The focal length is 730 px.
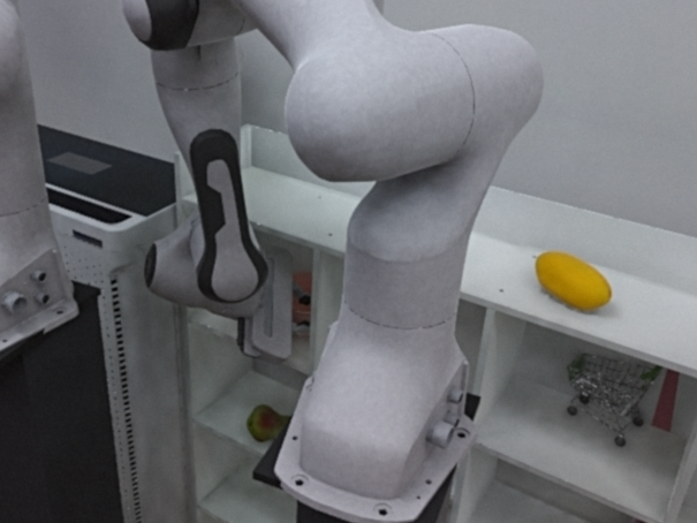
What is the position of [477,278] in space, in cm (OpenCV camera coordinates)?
(18.2, 2.3, 103.6)

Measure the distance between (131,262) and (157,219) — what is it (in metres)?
0.083

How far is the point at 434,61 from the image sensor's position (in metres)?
0.549

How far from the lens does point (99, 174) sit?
132.2 cm

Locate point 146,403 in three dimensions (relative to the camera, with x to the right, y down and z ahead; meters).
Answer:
(-0.375, 0.264, 1.335)

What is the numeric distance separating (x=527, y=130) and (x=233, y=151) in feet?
1.583

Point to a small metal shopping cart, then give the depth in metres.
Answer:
[572,374], 1.129 metres

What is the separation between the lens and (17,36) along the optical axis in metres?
0.686

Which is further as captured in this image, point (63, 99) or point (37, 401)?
point (63, 99)

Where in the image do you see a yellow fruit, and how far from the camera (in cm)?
(563, 267), 96.8 cm

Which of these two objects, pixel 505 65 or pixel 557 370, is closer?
pixel 505 65

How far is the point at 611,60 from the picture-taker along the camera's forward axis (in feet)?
3.397

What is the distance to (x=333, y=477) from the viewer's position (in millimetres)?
649

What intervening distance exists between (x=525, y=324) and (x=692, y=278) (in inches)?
10.28

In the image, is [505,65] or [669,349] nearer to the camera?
[505,65]

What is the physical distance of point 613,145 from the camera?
42.51 inches

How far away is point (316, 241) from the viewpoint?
43.55 inches

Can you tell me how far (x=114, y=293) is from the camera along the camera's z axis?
47.31 inches

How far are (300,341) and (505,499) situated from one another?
46.3cm
